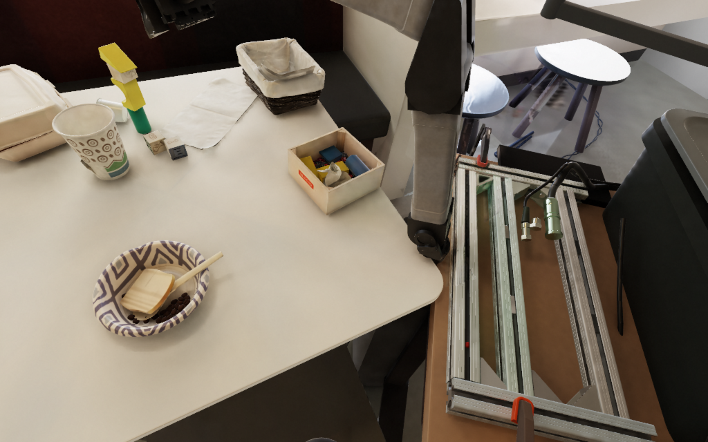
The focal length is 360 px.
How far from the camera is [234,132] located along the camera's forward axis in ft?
2.567

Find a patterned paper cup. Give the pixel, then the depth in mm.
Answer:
(108, 162), 633 mm

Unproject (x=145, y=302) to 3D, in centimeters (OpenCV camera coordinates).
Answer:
(-29.3, 11.4, 50.8)

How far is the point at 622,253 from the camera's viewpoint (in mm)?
633

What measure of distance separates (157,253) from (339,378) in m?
0.440

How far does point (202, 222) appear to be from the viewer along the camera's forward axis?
63.1cm

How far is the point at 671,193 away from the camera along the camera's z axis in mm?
563

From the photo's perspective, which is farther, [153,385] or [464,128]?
[464,128]

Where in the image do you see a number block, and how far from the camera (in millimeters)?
(154, 143), 699 millimeters

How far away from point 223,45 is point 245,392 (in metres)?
1.210

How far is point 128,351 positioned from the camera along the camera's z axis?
1.608 feet

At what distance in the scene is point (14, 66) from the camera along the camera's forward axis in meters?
0.719

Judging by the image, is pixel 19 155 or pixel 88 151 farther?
pixel 19 155

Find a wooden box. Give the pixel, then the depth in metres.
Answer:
[312,147], 0.713 metres

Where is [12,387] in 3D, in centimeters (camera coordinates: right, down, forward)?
(-42.5, 20.8, 45.0)

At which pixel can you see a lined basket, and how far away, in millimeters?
[301,94], 819 millimeters

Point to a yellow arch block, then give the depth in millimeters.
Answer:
(131, 87), 669 millimeters

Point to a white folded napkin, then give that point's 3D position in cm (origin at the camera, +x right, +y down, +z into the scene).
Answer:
(196,130), at (-33.7, -19.4, 77.1)

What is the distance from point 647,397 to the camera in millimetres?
541

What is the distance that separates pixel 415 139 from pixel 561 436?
0.442 m

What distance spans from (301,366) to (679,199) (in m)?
0.725

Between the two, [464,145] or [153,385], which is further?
[464,145]

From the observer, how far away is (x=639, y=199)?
656 mm
